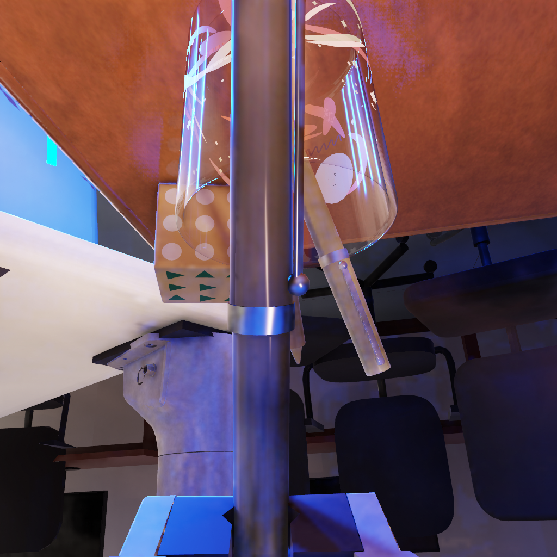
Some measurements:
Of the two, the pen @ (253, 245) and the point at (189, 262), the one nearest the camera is the pen @ (253, 245).
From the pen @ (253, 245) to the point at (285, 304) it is 0.01 m.
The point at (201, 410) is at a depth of 0.60 m.
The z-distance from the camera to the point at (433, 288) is 1.35 m.
